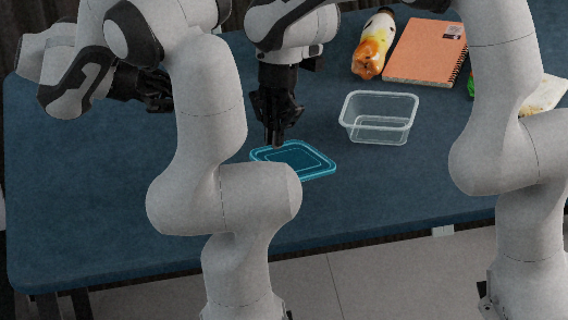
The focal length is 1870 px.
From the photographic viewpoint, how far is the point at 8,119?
3880mm

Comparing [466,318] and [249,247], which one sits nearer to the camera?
[249,247]

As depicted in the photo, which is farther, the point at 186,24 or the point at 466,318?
the point at 466,318

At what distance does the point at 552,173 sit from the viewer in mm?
3064

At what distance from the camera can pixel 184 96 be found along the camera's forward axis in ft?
9.593

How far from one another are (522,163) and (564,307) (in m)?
0.290

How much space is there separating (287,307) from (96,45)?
1446mm

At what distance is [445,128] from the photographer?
145.71 inches

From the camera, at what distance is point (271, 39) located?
10.882ft

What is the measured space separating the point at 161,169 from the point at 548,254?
0.872m

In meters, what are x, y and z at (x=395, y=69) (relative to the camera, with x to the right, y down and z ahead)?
(0.228, -0.186, 3.847)

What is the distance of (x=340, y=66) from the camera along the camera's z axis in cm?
389.7

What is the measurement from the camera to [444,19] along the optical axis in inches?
157.07

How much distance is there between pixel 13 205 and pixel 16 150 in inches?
6.81

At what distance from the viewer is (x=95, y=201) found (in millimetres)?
3640

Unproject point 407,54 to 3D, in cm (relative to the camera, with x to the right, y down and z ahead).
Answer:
(25.4, -21.7, 388.1)
